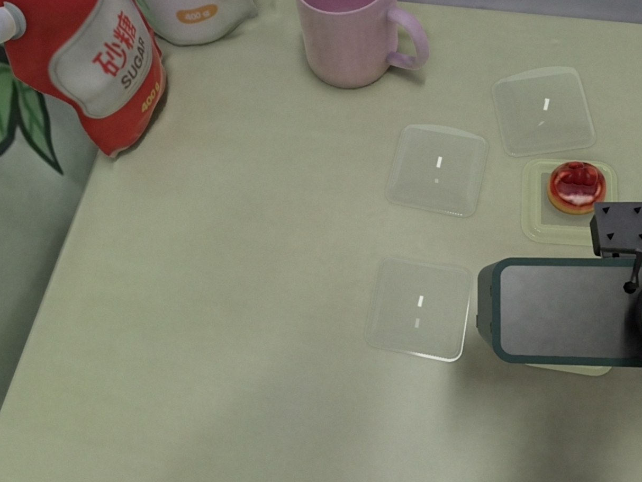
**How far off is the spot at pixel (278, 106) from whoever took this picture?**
around 52.9 cm

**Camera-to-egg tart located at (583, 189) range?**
around 44.7 cm

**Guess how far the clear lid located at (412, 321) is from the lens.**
around 42.1 cm

